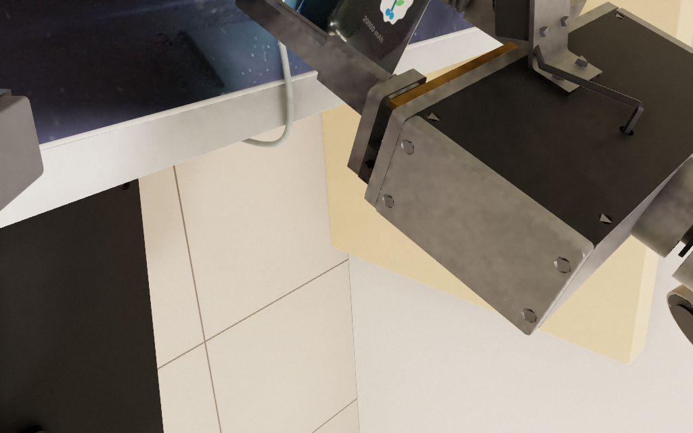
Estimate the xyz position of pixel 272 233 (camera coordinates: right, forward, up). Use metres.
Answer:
(-0.164, 1.535, -0.038)

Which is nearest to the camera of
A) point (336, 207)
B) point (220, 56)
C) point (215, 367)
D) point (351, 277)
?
point (220, 56)

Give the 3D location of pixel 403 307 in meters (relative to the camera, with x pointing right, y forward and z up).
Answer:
(0.139, 1.680, -0.221)

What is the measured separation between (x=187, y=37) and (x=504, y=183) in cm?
23.2

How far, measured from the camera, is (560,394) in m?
1.437

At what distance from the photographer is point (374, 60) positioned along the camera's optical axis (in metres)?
0.449

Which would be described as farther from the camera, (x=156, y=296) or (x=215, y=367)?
(x=215, y=367)

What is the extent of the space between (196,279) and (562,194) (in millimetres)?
1257

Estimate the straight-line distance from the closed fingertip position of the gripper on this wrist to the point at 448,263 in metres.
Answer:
0.152

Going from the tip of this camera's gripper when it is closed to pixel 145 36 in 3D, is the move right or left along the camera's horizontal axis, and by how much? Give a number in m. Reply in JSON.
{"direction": "left", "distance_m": 0.108}

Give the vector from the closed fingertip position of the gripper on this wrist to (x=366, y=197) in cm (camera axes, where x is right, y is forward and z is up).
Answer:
(0.4, 16.1, -0.4)

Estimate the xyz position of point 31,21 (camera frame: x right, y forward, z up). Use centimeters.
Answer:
(-14.4, 31.7, 8.9)

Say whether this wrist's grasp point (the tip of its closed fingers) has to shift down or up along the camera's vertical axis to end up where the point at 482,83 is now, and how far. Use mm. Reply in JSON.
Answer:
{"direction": "up", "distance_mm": 37}

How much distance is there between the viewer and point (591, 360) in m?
1.352

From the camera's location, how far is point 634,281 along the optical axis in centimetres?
116.0

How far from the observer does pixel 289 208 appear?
5.094 feet

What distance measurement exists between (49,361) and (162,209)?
19.70 inches

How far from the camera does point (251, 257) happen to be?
4.942ft

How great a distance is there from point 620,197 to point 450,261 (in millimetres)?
59

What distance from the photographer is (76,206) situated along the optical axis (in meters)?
0.814

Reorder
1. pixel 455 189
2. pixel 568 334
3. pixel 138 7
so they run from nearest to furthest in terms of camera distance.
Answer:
pixel 455 189
pixel 138 7
pixel 568 334

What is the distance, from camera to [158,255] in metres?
1.324

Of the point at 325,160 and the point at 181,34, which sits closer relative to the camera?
the point at 181,34

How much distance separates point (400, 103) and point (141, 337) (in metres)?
0.782

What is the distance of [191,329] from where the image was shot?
143.3 cm

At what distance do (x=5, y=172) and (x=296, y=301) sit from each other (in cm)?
158.0

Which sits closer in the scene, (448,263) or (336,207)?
(448,263)
